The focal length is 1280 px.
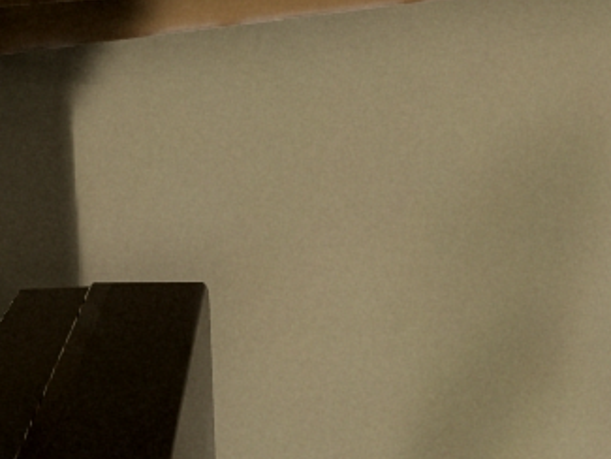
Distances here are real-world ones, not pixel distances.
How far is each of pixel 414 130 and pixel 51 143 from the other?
0.040 m

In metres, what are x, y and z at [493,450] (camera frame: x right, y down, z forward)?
(0.021, 0.025, 0.143)

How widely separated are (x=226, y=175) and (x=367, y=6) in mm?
19

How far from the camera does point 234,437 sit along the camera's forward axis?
0.115 meters

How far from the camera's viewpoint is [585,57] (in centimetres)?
13.7

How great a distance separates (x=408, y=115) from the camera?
0.395 ft

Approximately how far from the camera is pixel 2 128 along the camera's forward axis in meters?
0.091

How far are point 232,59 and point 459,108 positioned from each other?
3.0 cm

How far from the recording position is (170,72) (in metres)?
0.100

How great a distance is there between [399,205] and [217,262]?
0.88 inches

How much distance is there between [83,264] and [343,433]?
3.7 cm

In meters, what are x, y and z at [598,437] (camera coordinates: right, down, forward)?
(0.036, 0.026, 0.159)

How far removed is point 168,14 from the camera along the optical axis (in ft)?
0.309

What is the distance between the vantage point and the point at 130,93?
9.8 cm

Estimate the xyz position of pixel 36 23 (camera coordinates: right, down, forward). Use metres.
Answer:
(-0.018, -0.014, 0.087)

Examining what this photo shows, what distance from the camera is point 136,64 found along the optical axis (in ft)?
0.322

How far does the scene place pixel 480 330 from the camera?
136mm
